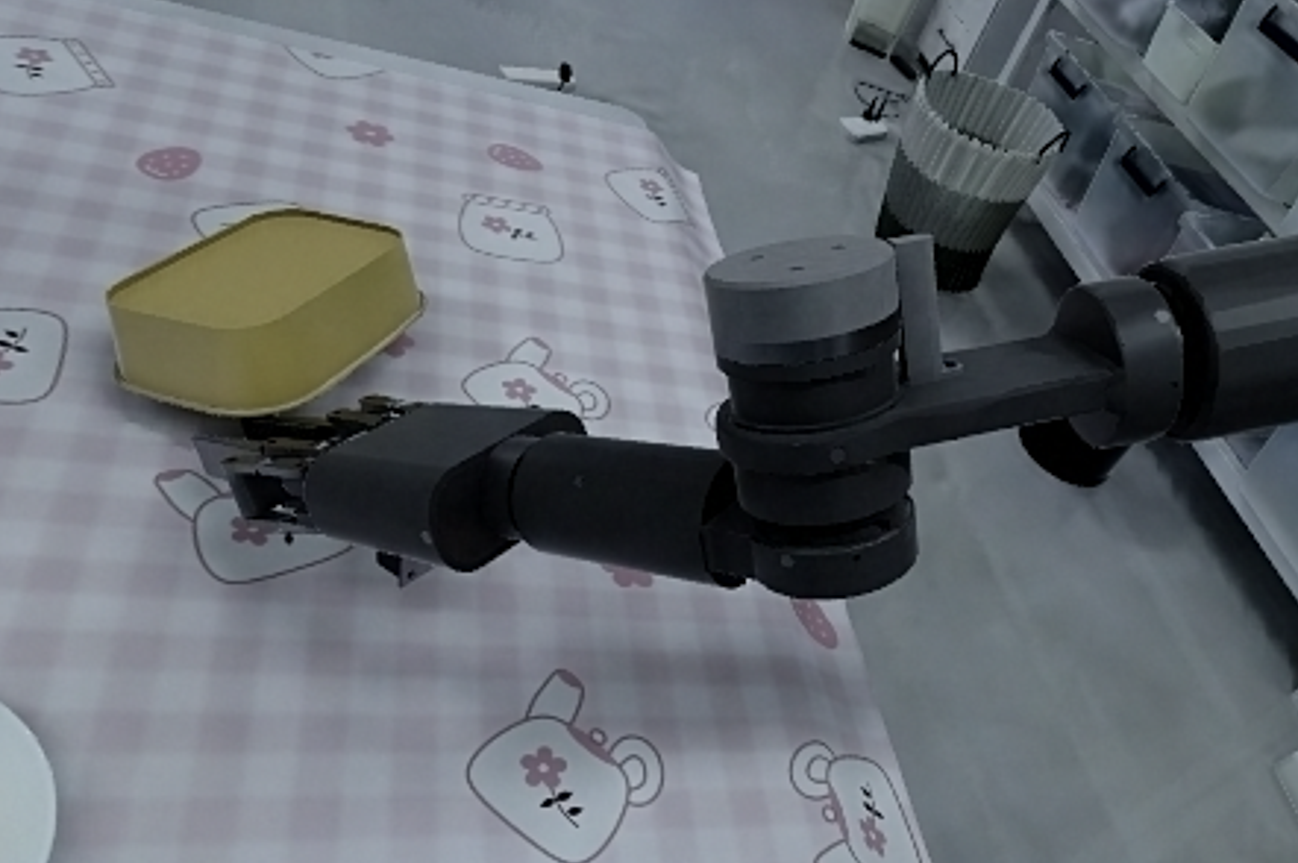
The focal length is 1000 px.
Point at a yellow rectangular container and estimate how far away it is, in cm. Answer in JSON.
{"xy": [303, 286], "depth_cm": 54.1}
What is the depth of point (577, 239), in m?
0.786
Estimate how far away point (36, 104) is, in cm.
67.7
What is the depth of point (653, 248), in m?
0.814
